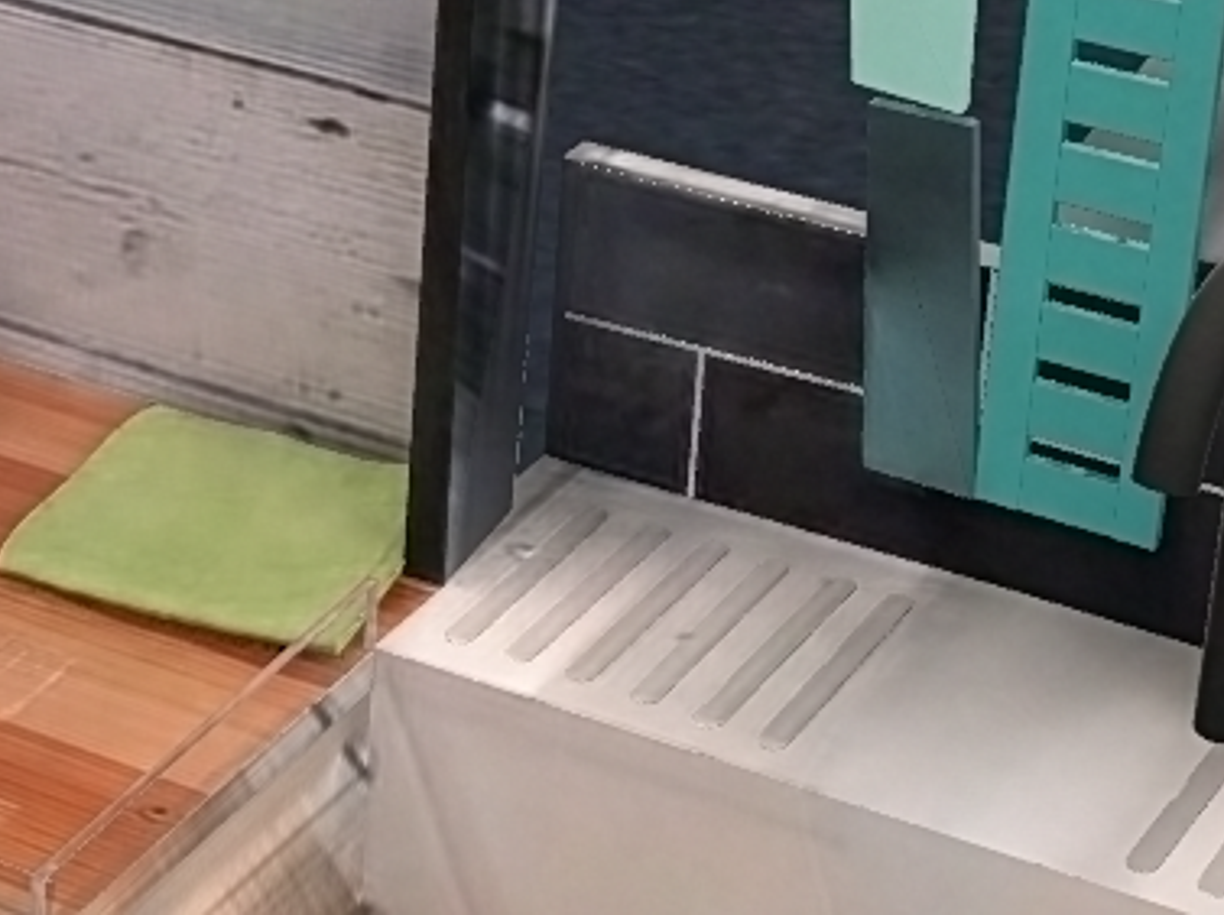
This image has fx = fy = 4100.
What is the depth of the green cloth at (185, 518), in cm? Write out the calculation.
Physical span ≈ 10.5 cm
Opposite edges: (58, 487), (400, 571)
Apparent span = sqrt((400 - 58)^2 + (571 - 487)^2) = 352 px
Distance = focal length * physical span / apparent span = 4100 * 10.5 / 352 = 122.3 cm
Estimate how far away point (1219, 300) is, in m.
0.98
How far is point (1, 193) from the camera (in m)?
1.24
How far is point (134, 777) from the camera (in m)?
1.05
